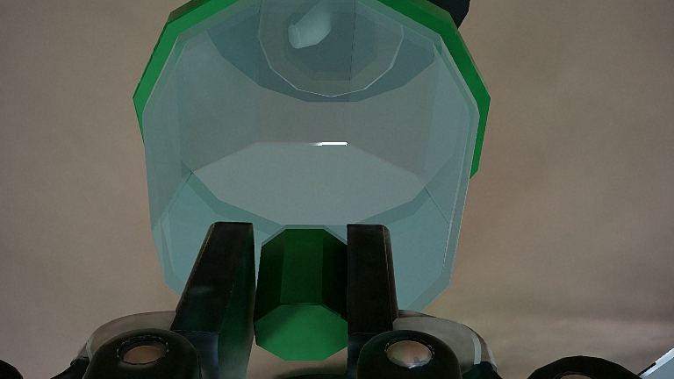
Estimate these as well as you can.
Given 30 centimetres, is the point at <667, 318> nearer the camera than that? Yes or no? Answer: no
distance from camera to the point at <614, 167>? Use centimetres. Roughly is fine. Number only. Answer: 40
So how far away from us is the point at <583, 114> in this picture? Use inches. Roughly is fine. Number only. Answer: 15
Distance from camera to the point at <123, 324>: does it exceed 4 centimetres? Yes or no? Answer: yes
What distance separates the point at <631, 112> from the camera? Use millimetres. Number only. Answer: 371
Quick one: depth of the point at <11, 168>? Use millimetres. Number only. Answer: 394
